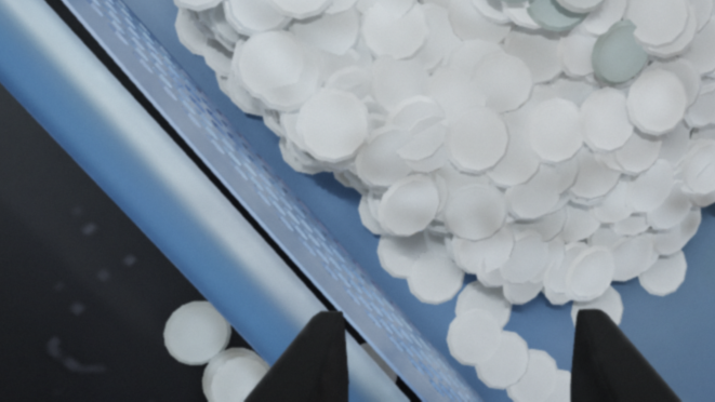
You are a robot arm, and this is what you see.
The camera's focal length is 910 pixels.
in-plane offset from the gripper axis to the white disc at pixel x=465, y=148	right 1 mm, then down 32 mm
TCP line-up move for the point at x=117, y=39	left 66 mm, then up 2 mm
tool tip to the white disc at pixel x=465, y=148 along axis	93 mm
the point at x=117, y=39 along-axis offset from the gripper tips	82 mm
